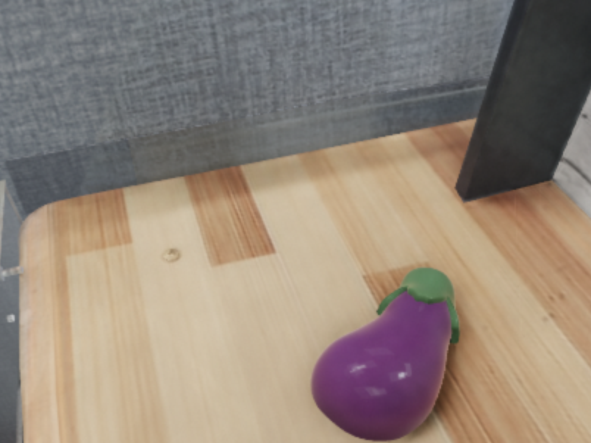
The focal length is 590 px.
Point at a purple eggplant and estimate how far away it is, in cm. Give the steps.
Location: (365, 365)
Edges: (365, 323), (435, 400)
Size in pixels = √((435 - 365)² + (400 - 323)²) = 104 px
True size ≈ 3.5 cm
Distance from the camera = focal length · true size / size in pixels = 590 · 3.5 / 104 = 19.9 cm
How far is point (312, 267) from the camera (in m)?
0.253
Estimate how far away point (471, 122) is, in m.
0.320
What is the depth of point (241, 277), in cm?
25.1
